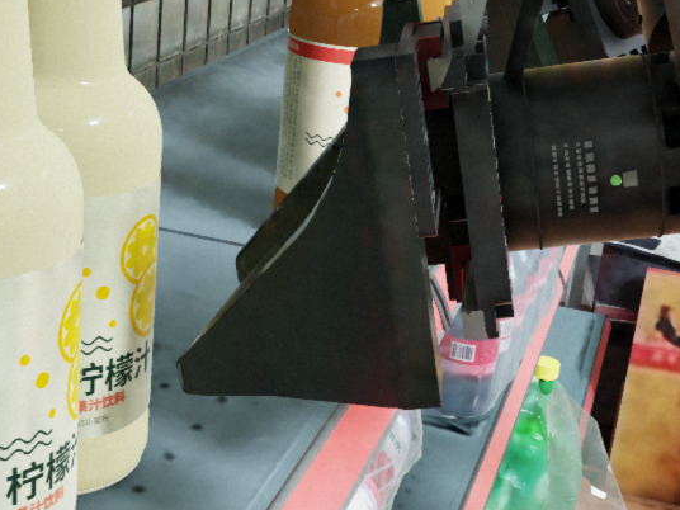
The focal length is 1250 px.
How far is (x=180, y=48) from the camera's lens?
47.19 inches

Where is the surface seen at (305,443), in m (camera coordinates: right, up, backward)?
(-0.013, -0.071, -0.472)

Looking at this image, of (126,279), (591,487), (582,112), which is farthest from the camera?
(591,487)

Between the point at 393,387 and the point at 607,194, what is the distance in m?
0.086

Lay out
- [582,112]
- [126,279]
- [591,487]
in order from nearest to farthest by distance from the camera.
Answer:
[582,112]
[126,279]
[591,487]

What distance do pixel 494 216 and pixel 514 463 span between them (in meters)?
1.132

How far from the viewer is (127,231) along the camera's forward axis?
15.44 inches

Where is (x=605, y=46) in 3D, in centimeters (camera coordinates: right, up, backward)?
(14.3, 11.2, -67.8)

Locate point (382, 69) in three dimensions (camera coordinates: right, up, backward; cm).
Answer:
(1.1, 4.8, -32.4)

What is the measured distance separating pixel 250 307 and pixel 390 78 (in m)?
0.086

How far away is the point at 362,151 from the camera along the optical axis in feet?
1.094

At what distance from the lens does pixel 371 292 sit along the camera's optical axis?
0.348 meters

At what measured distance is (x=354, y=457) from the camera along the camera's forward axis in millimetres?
491

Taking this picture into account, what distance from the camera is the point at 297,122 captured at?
0.654m

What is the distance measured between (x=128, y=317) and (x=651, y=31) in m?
0.194

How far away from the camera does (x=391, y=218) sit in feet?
1.107

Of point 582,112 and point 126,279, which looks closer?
point 582,112

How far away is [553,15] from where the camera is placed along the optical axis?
0.773 meters

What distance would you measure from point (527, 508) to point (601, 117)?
1156 millimetres

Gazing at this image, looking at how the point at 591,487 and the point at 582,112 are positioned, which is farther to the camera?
the point at 591,487

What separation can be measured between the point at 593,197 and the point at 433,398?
0.078 metres

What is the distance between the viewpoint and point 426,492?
1.031 metres
